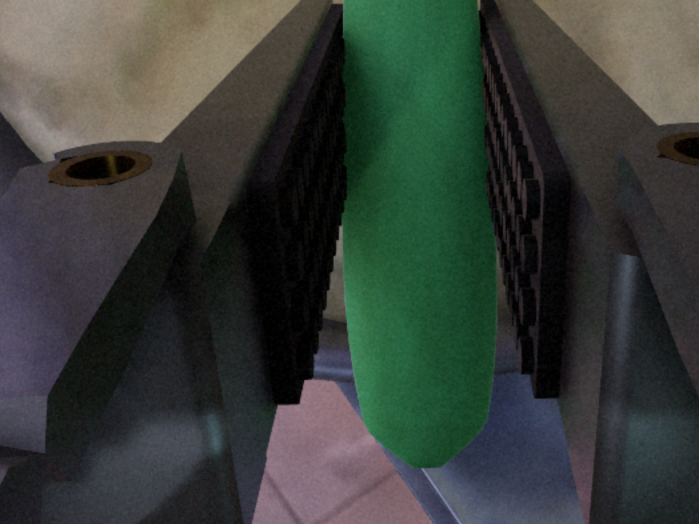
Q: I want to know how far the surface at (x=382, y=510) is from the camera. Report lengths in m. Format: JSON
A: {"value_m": 0.951}
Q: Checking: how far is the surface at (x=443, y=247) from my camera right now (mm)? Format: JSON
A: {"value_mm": 106}
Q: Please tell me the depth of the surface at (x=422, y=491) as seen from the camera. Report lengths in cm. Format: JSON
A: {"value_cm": 26.8}
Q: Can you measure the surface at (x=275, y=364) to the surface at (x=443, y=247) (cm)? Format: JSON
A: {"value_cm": 4.1}
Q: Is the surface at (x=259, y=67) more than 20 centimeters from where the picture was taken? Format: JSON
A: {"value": false}
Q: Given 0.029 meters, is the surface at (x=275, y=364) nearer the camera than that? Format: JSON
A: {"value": false}
